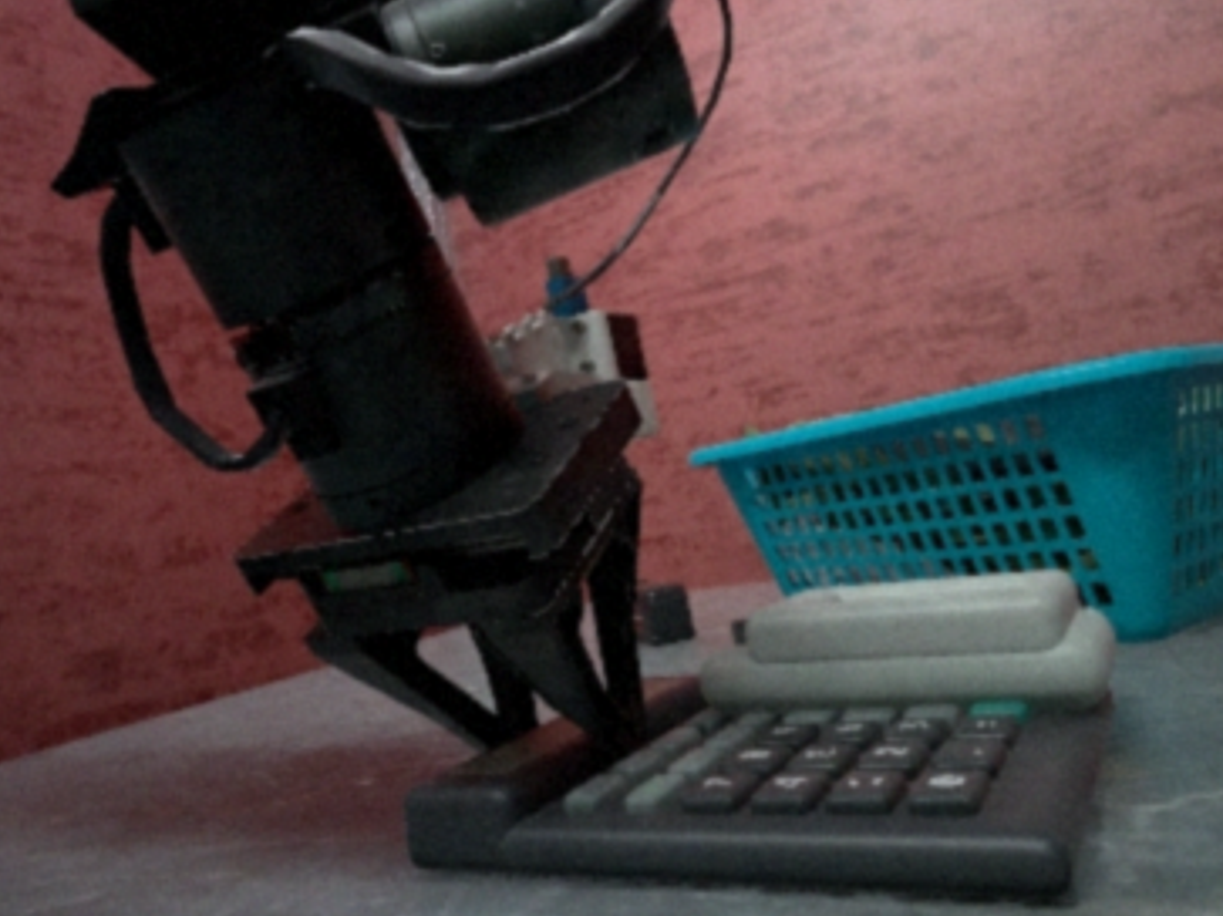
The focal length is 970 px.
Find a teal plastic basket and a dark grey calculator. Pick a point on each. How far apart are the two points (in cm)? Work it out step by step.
Teal plastic basket: at (1123, 510), depth ~ 36.1 cm
Dark grey calculator: at (850, 799), depth ~ 20.3 cm
Difference across the image ~ 14.4 cm
Depth difference = 36.1 - 20.3 = 15.8 cm
Total distance = sqrt(difference across the image**2 + depth difference**2) = sqrt(14.4**2 + 15.8**2) = 21.4 cm
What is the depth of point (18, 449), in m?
0.67
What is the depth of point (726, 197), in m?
0.93
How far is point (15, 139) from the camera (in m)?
0.71
